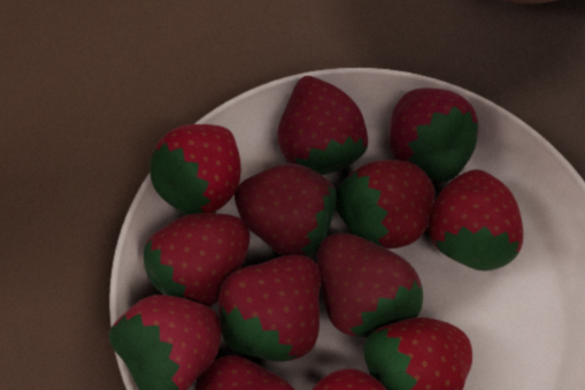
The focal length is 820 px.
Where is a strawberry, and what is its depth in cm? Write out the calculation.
Location: (166, 367)
Edge pixels: (132, 375), (202, 305)
Size in pixels = sqrt((202 - 132)^2 + (375 - 305)^2) = 99 px
Real size ≈ 3.3 cm
Distance from the camera = focal length * real size / size in pixels = 820 * 3.3 / 99 = 27.3 cm
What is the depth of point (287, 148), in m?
0.31
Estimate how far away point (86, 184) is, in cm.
34.0
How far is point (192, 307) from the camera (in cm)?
27.4
